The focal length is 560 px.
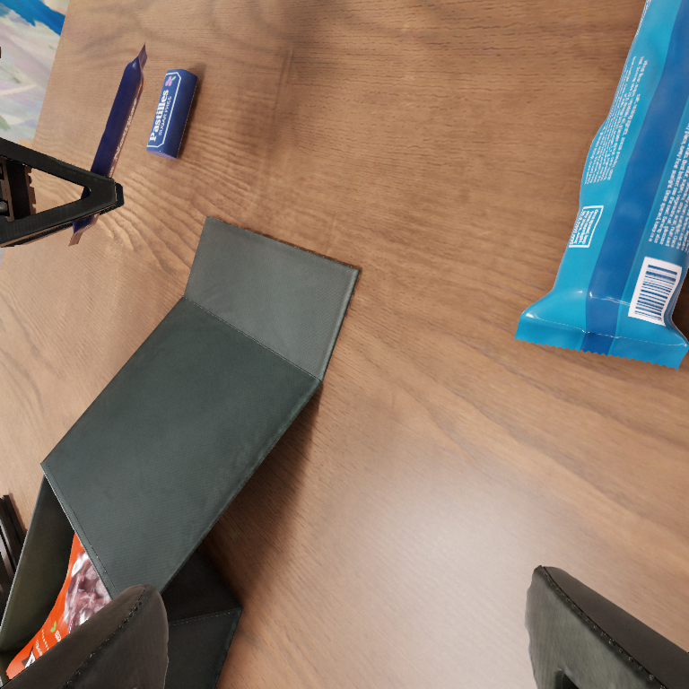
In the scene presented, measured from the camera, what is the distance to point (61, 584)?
50.1 cm

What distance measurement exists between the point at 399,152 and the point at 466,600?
24.7 centimetres

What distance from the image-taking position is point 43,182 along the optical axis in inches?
33.55

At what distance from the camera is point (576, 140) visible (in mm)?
255

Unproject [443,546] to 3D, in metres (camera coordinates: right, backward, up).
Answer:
(0.049, -0.274, -0.100)

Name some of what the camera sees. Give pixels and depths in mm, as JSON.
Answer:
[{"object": "small blue candy pack", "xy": [175, 112], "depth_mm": 521}]

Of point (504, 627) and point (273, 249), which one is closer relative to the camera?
point (504, 627)

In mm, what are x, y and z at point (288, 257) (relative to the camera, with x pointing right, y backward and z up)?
(-39, -389, 61)

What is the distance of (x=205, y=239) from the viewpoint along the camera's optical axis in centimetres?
47.4

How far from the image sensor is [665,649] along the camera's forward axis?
2.51 inches

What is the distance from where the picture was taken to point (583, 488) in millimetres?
231

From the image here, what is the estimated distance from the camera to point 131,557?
1.142ft

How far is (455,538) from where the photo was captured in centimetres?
27.0

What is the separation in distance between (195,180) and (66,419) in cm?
33.1

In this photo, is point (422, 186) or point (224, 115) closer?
point (422, 186)

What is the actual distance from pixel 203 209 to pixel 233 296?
0.11m

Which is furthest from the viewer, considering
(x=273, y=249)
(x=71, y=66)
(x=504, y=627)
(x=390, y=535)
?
(x=71, y=66)

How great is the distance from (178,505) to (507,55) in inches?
12.70
